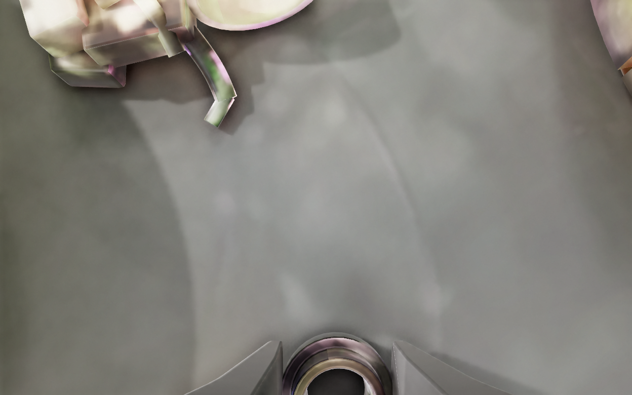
[INFO] the small dark bearing at column 325, row 354 distance from viewpoint: 0.108 meters
[INFO] camera-to-pixel column 419, row 201 distance: 0.129 meters
[INFO] pixel column 42, row 108 camera depth: 0.133 meters
[INFO] pixel column 341, row 378 depth value: 0.123 meters
